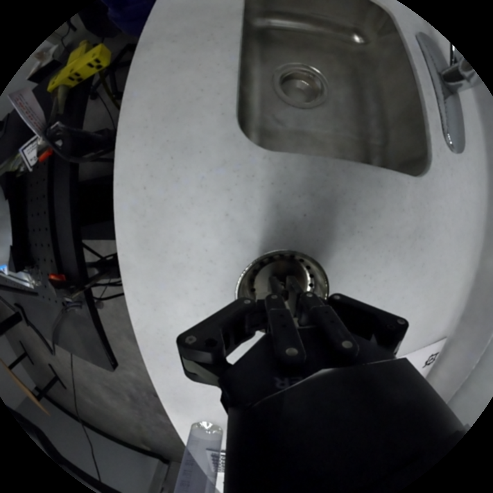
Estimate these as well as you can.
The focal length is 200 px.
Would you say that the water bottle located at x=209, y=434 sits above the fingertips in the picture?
no
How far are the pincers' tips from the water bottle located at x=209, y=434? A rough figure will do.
15 in
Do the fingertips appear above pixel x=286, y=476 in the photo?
yes
